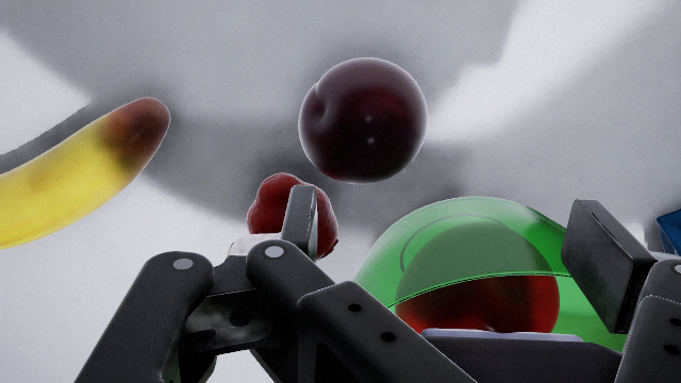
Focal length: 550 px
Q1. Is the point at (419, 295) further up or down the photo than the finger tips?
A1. The point at (419, 295) is further down in the photo.

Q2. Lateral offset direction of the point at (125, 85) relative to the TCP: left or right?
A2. For the point at (125, 85), it's left.

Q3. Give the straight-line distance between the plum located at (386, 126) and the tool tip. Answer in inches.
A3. Close to 1.7 in.

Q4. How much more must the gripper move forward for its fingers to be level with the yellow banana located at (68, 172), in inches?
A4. Roughly 2.3 in ahead of the tips.

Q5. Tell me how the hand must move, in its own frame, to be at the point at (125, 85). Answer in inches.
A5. It's 5.0 in left, 0.7 in up and 3.3 in forward in the gripper's frame.

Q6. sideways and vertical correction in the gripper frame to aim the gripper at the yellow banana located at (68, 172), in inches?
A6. Go 5.8 in left and 0.5 in down.

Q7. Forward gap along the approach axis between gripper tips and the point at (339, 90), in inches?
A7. 1.9 in from the fingertips.

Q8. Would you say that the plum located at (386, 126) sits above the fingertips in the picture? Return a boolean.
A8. True.

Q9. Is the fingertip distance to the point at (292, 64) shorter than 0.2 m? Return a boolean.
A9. true

